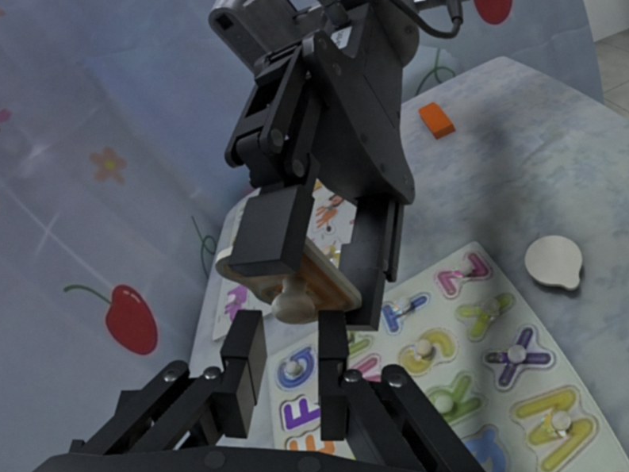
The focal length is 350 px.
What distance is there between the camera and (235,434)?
7.5 cm

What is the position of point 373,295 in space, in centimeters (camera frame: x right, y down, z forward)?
(2.0, 2.0, 11.6)

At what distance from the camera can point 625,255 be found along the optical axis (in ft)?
0.635

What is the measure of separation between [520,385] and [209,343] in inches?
13.93

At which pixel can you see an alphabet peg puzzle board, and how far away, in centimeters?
(507,438), 16.5 centimeters

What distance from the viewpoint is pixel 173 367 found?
0.253 feet

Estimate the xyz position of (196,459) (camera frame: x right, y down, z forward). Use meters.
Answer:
(-0.020, 0.037, 0.049)

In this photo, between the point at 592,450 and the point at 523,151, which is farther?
the point at 523,151

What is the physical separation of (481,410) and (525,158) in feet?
0.871

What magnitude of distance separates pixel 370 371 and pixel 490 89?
0.442 metres

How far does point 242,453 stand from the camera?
0.167ft

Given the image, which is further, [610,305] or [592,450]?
[610,305]

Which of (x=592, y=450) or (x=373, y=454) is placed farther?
(x=592, y=450)

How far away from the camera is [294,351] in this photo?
0.318 metres

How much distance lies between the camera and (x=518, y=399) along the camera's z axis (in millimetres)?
178

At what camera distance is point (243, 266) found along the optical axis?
0.086m

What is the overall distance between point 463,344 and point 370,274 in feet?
0.497

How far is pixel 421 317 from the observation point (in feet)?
0.871
